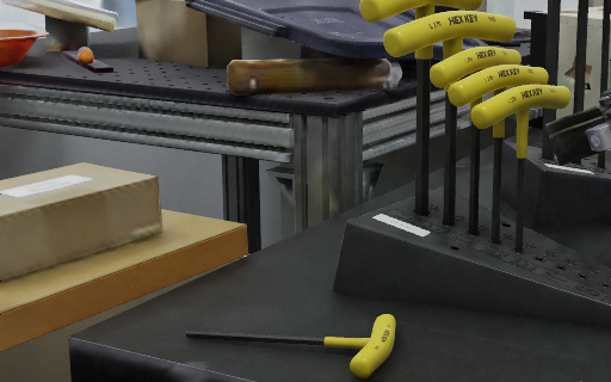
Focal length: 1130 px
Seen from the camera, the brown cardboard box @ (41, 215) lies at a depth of 0.764 meters.
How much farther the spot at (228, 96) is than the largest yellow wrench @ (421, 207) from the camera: 0.326 meters.
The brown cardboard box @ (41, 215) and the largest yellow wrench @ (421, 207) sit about 0.269 meters from each other.
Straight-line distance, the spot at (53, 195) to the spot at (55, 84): 0.517 meters.
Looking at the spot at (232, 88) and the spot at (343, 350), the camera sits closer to the spot at (343, 350).
